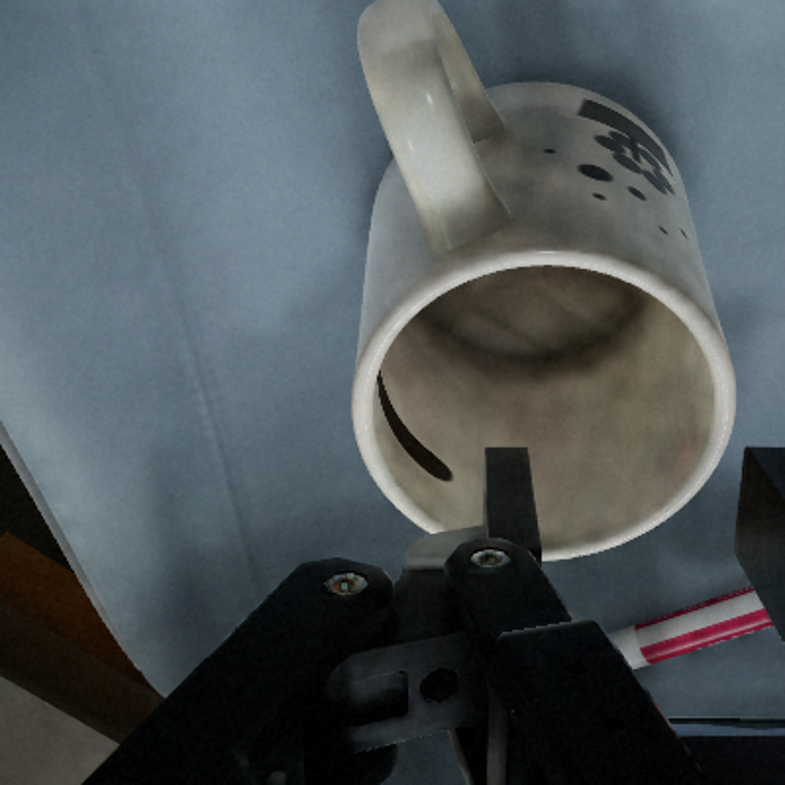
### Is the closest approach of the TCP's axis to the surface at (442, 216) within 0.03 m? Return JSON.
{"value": false}

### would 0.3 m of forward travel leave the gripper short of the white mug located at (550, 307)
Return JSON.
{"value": false}

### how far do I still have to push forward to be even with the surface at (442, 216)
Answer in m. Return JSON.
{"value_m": 0.048}

